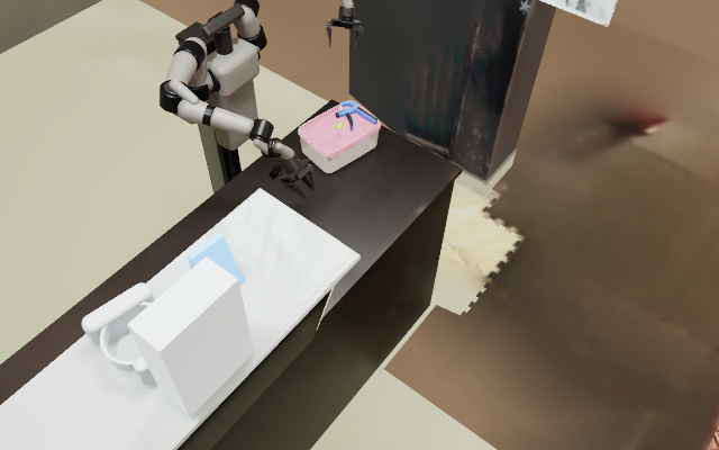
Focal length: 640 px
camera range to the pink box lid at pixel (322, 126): 7.5 feet
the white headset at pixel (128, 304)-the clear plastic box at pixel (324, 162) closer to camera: the white headset
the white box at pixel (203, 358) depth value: 4.3 feet
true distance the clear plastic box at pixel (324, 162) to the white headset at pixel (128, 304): 3.2 feet
